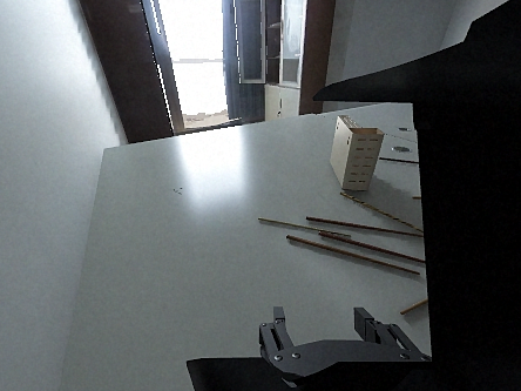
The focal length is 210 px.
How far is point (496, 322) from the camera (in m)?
0.012
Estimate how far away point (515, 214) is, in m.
0.013
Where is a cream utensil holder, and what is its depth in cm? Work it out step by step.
Position in the image: (354, 148)
Edge pixels: (345, 189), (360, 128)
Apparent size = √((360 − 345)² + (189 − 128)²) = 63 px
True size ≈ 16.7 cm
Distance from the camera = focal length × true size / apparent size = 210 × 16.7 / 63 = 55.7 cm
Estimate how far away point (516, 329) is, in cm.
1.2
